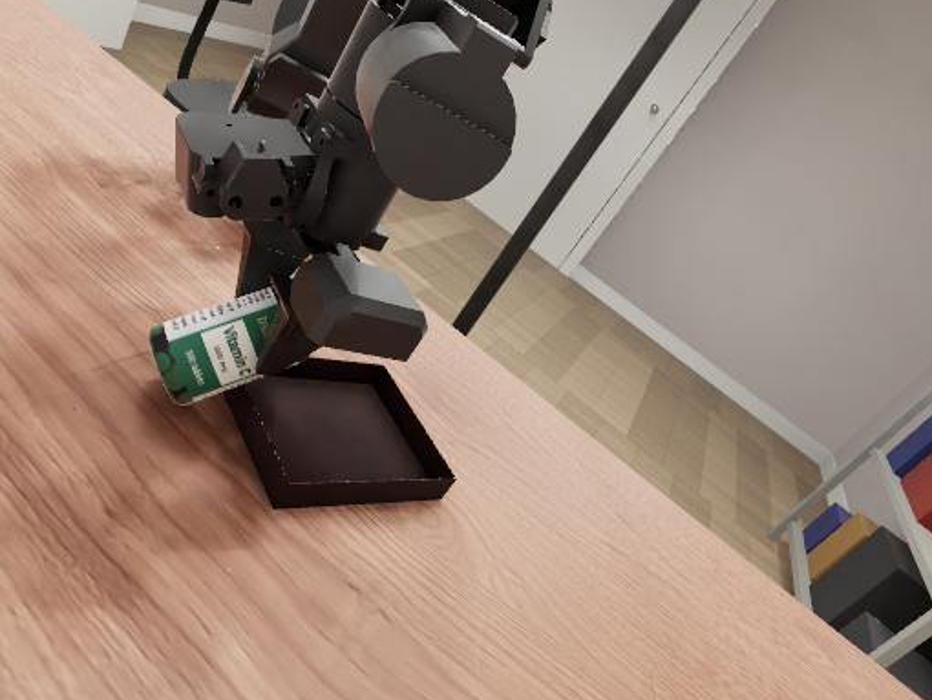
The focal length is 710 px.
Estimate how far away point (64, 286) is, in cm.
45.2
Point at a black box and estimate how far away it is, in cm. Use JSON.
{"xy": [311, 423], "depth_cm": 47.5}
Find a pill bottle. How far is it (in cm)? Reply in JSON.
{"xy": [243, 322], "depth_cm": 40.2}
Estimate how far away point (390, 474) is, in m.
0.48
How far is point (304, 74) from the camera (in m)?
0.58
